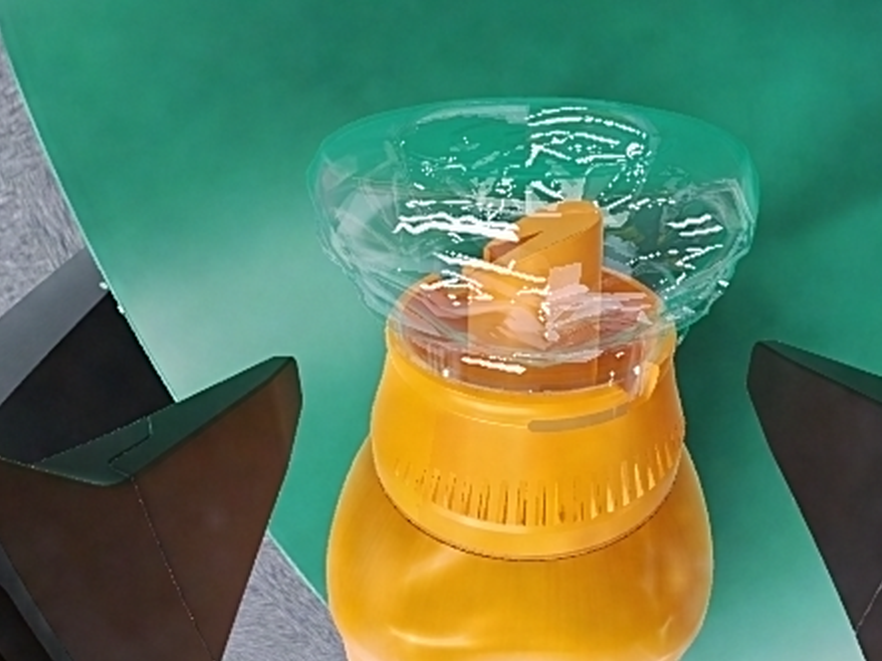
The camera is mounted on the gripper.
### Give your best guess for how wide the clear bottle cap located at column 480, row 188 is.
4.9 centimetres

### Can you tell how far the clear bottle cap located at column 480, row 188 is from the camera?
6.0 centimetres

